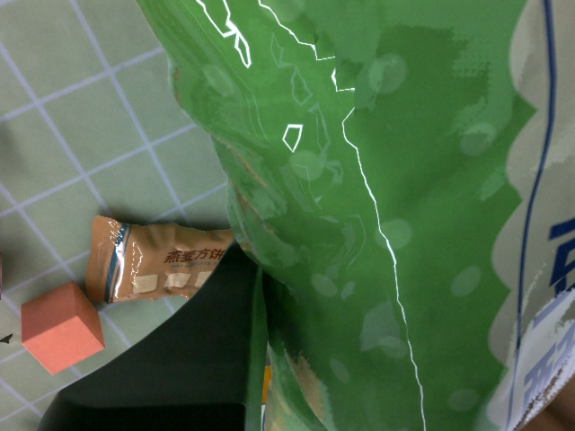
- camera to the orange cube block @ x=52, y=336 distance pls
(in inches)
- 11.8 inches
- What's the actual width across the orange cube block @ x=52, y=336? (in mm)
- 53 millimetres
